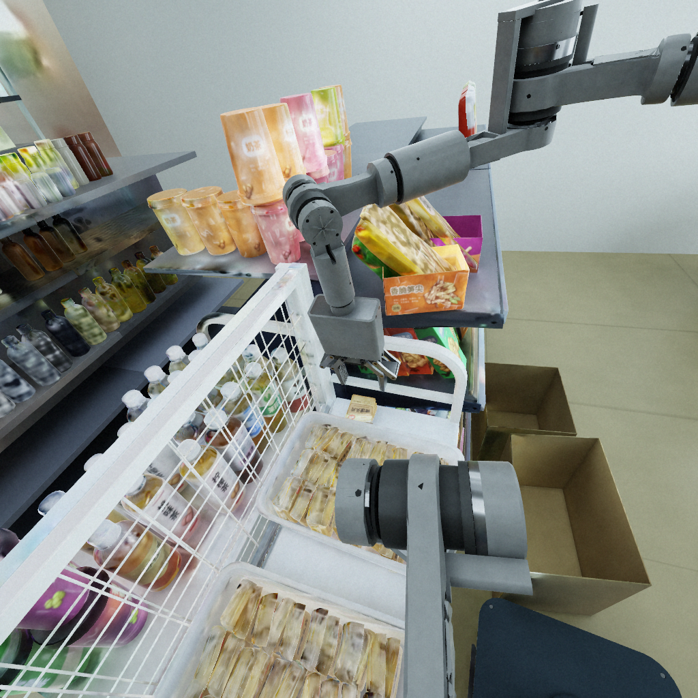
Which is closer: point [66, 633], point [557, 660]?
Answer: Point [66, 633]
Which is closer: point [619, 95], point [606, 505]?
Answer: Point [619, 95]
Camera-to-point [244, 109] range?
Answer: Roughly 0.518 m
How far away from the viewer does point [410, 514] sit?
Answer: Roughly 0.156 m
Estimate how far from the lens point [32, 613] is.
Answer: Roughly 0.347 m
